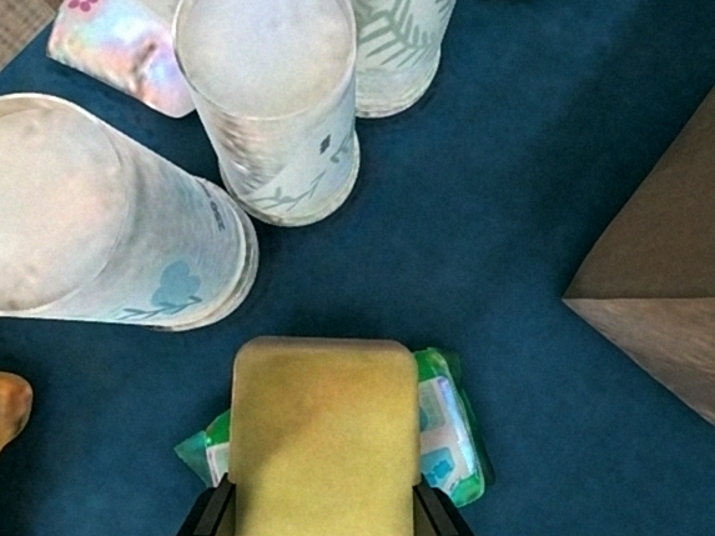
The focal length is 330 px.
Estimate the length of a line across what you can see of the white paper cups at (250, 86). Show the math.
Physical span ~ 4.9 cm
Edge pixels: (188, 88), (355, 83)
Span in pixels = sqrt((355 - 188)**2 + (88 - 83)**2) = 167 px
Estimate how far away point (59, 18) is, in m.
0.175
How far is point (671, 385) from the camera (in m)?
0.165
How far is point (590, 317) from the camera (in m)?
0.166
